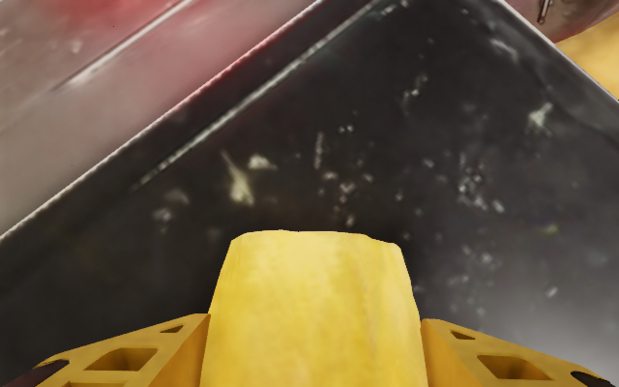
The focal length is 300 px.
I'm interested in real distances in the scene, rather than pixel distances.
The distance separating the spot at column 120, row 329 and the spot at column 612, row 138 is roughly 0.23 meters.
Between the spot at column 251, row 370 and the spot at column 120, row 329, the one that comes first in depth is the spot at column 251, row 370.
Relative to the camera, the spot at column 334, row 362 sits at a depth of 0.07 meters.
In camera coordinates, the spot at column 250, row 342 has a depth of 0.08 meters.
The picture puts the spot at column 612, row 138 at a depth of 0.14 meters.
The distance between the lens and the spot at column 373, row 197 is 0.13 meters.
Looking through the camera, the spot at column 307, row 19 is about 0.15 meters away.
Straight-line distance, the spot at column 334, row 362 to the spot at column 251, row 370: 0.02 meters.
